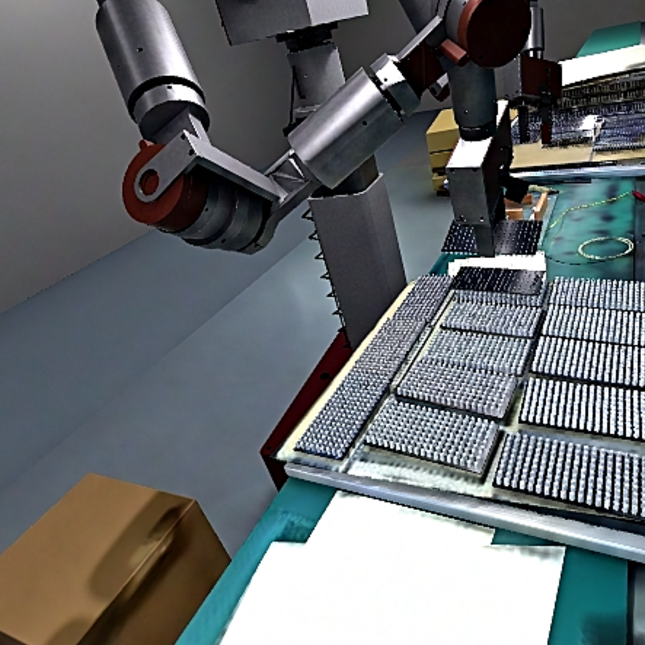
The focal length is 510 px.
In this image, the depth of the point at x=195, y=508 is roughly 4 feet.
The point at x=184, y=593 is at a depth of 4 feet.
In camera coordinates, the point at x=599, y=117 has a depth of 5 feet.
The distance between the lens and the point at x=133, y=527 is 4 feet.
